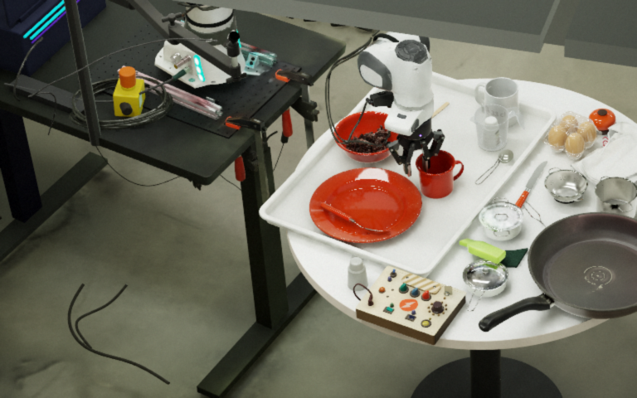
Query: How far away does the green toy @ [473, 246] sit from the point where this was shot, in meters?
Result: 4.39
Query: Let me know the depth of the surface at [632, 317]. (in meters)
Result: 5.26
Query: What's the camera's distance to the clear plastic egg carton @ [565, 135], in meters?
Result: 4.61
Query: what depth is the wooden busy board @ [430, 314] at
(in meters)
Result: 4.25
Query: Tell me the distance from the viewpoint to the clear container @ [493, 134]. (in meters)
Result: 4.63
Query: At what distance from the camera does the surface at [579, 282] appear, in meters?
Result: 4.32
